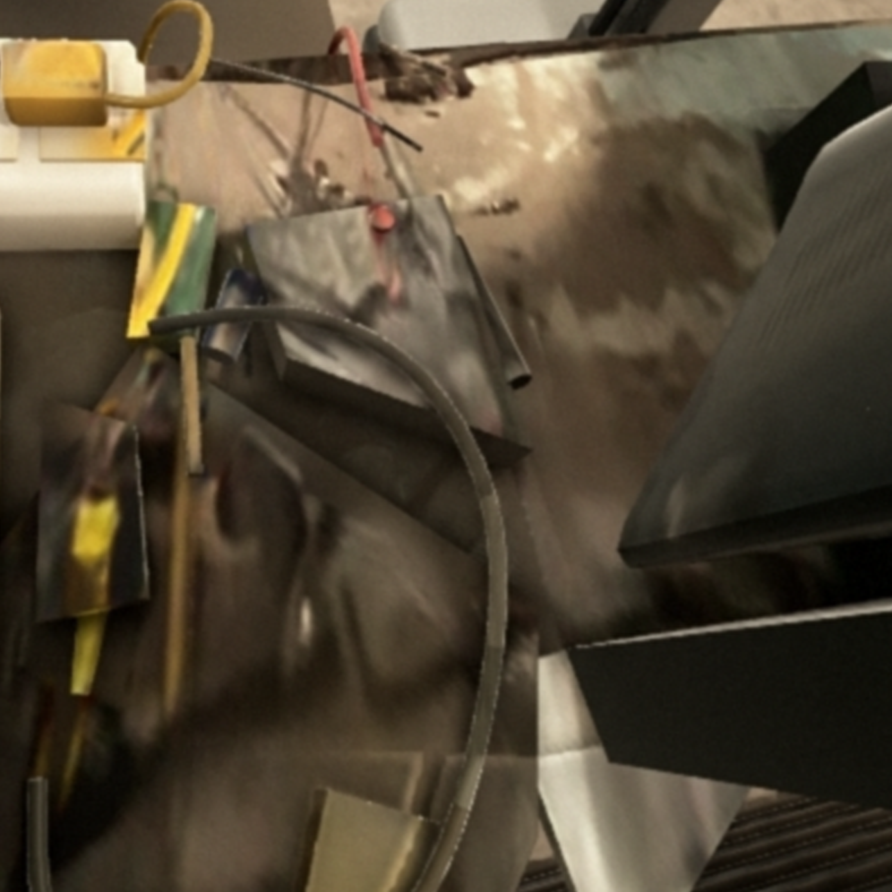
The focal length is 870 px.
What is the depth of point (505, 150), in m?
0.445
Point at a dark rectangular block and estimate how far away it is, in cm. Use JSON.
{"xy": [96, 524], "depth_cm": 34.2}
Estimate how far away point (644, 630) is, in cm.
38.6
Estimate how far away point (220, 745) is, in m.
0.334
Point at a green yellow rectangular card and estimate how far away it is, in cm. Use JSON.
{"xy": [182, 254], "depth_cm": 38.1}
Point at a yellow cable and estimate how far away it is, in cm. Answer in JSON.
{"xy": [184, 89], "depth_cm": 37.3}
